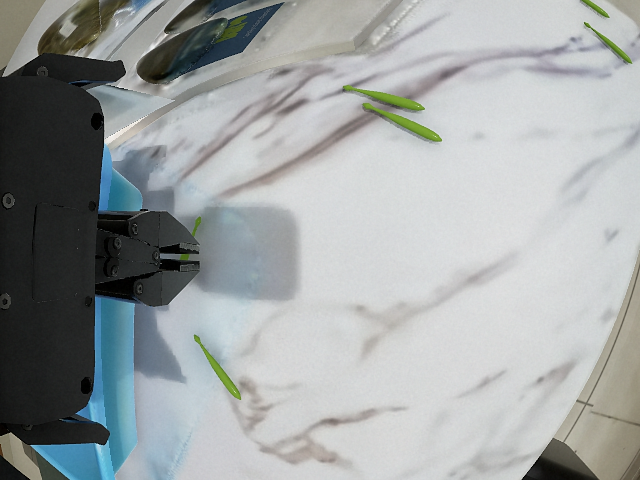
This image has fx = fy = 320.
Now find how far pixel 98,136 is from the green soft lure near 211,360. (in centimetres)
About 14.1 centimetres apart.
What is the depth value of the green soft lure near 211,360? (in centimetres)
I'd estimate 16.6 centimetres.
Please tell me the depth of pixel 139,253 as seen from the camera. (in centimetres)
That's 10.4 centimetres.
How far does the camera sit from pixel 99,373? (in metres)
It's 0.129 metres away.
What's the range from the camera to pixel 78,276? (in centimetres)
Looks like 5.7 centimetres.
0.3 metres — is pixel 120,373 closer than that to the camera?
Yes.
